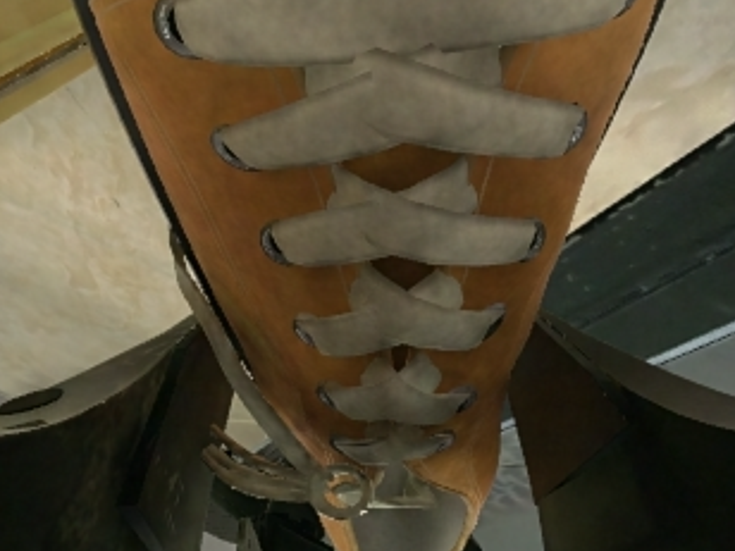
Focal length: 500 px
Given the spot at [215, 411] and the spot at [349, 211], return the one closer to the camera.
=> the spot at [349, 211]
Estimate how far from the lens the spot at [602, 70] is.
=> 59 mm
How far is the spot at [476, 246] from where the picture was taken?
=> 68 mm
Along the viewing direction, how far away is the spot at [385, 134]?
=> 56 mm
i need the depth for the spot at [144, 459]
=> 87 mm
